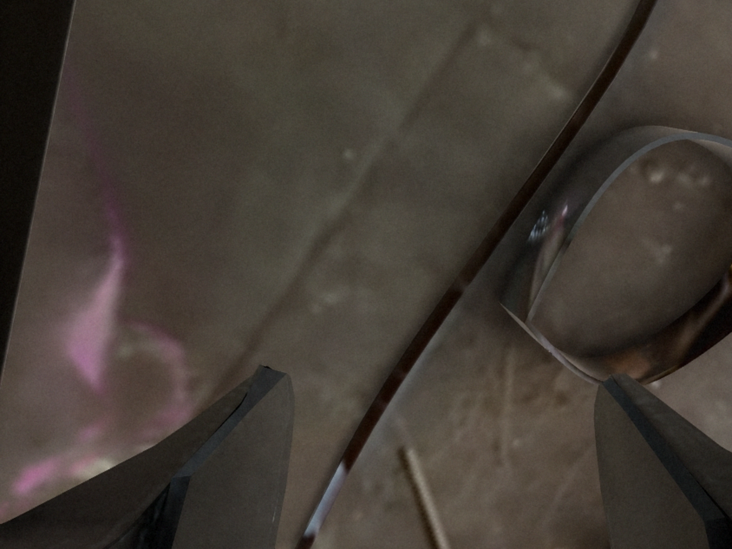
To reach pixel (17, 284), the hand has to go left.
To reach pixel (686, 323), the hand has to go right.
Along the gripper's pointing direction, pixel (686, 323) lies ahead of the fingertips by 16 centimeters.
